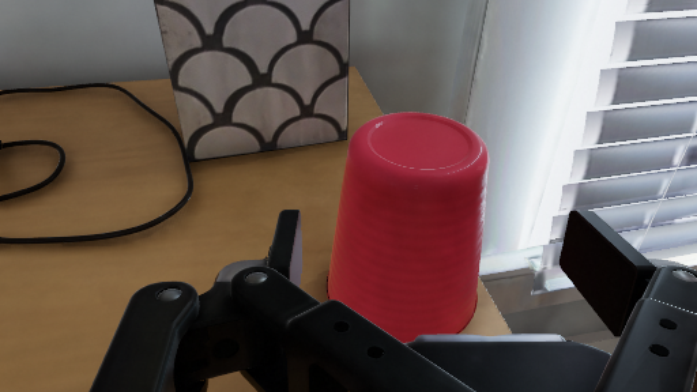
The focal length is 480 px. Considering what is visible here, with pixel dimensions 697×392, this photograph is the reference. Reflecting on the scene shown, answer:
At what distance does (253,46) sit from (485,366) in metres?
0.252

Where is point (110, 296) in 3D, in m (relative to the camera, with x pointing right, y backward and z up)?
(-0.114, -0.233, -0.048)

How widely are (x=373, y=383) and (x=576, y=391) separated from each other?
3.6 cm

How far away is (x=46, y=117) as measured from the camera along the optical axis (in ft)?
1.220

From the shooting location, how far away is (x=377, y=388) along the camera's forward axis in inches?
3.01

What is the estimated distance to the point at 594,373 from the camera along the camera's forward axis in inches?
3.46

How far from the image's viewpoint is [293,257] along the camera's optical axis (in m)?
0.127

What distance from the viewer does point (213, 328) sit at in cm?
10.6

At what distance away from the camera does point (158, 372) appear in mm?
84

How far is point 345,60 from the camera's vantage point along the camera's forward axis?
317 mm

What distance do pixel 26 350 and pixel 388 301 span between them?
0.514 feet

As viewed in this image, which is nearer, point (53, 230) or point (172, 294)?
point (172, 294)

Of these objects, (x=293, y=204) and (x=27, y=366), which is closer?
(x=27, y=366)

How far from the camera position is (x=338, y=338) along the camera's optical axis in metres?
0.086

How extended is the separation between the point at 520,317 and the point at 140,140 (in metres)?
0.730

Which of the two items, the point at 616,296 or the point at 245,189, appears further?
the point at 245,189

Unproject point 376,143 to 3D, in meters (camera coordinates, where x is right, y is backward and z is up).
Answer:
(0.011, -0.190, 0.021)

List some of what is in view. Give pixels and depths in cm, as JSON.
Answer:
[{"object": "black cable", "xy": [104, 85], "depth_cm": 40.2}]
